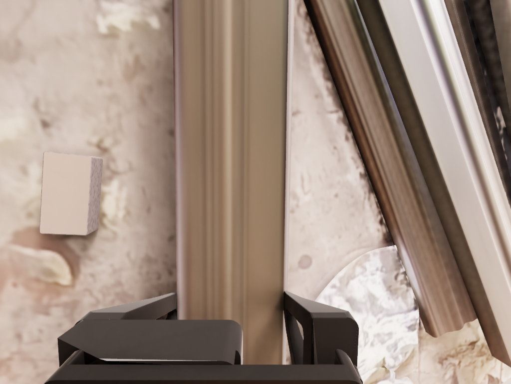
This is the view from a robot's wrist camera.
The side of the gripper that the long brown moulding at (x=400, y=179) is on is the right.
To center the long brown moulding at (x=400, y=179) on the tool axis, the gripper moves 6 in to the right and 3 in up.
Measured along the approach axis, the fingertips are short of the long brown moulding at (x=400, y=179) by 3 in.
